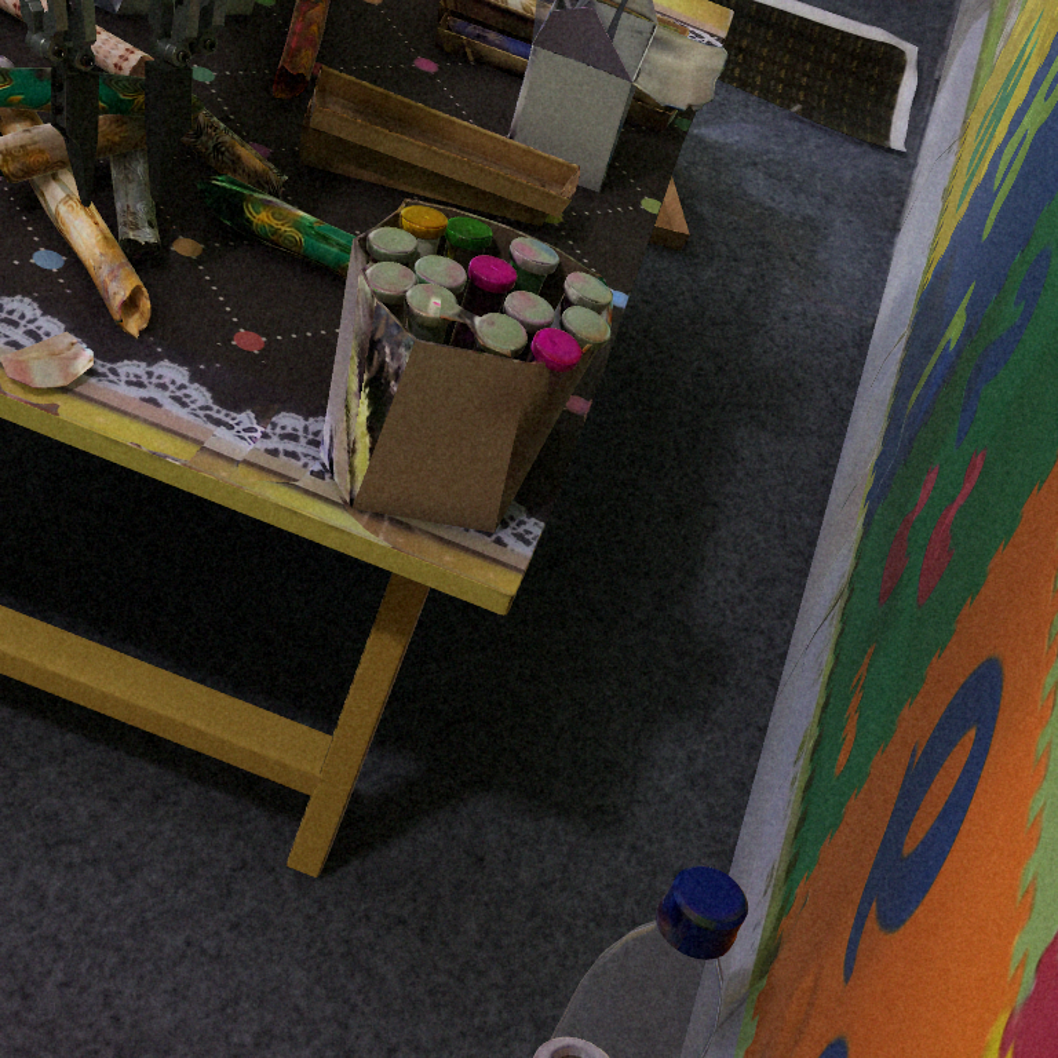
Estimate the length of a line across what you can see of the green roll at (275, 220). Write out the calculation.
Actual span ≈ 2.3 cm
Edges: (263, 246), (284, 202)
Span in the image = sqrt((284 - 263)^2 + (246 - 202)^2) = 49 px
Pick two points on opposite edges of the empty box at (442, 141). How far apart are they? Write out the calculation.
Actual span ≈ 3.0 cm
Edges: (431, 170), (452, 117)
Span in the image = sqrt((452 - 431)^2 + (170 - 117)^2) = 57 px
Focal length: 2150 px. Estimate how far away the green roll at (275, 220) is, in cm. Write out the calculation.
Distance from the camera = focal length * actual span / span in the image = 2150 * 2.3 / 49 = 100.9 cm
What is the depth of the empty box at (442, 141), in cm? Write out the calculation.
Distance from the camera = focal length * actual span / span in the image = 2150 * 3.0 / 57 = 113.2 cm
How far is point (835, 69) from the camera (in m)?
1.910
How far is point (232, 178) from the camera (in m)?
1.016
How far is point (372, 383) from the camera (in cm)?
88.1
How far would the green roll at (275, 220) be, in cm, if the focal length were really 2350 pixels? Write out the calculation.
Distance from the camera = focal length * actual span / span in the image = 2350 * 2.3 / 49 = 110.3 cm
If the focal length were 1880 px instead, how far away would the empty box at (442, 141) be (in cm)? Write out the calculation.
Distance from the camera = focal length * actual span / span in the image = 1880 * 3.0 / 57 = 98.9 cm
